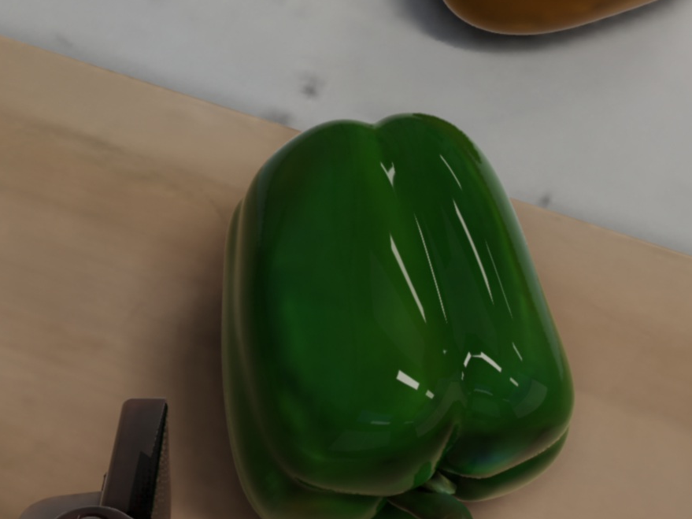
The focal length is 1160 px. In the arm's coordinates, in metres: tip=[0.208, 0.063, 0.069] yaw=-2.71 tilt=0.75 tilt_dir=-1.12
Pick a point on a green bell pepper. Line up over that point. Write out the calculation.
Green bell pepper: pixel (438, 302)
Where the gripper would land: (419, 426)
Gap right in the image ≈ 0.005 m
Gap up in the image ≈ 0.024 m
Image right, in the arm's axes = (cos(yaw), sin(yaw)) = (cos(-2.71), sin(-2.71)) = (-0.908, -0.418)
Image up, in the arm's axes = (-sin(yaw), cos(yaw)) = (0.418, -0.908)
Move = gap right × image right + gap up × image up = 0.005 × (-0.908, -0.418) + 0.024 × (0.418, -0.908) = (0.005, -0.024) m
Target = tip + move = (0.208, 0.063) + (0.005, -0.024) = (0.213, 0.039) m
Length of the move = √(0.005² + (-0.024)²) = 0.025 m
Already lined up (within 0.02 m)? 0.025 ≥ 0.02, so no
